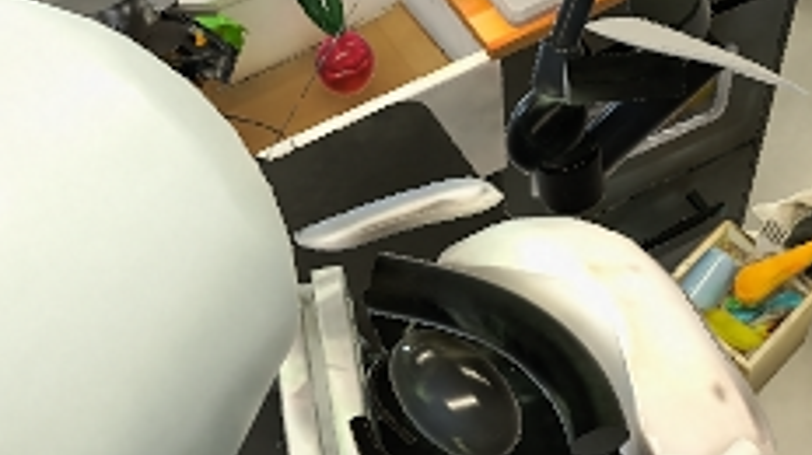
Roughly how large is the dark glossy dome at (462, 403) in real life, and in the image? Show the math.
Actual size ≈ 7.8 cm
Endpoints: (399, 340), (510, 451)
Size in the image = √((510 - 399)² + (451 - 340)²) = 157 px
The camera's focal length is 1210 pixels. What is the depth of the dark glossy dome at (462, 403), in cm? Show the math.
Distance from the camera = focal length · actual size / size in the image = 1210 · 7.8 / 157 = 60.1 cm
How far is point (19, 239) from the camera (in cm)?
18.6
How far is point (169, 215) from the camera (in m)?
0.203
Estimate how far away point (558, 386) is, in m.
0.566
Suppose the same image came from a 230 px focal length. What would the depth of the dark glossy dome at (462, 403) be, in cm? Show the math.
Distance from the camera = focal length · actual size / size in the image = 230 · 7.8 / 157 = 11.4 cm
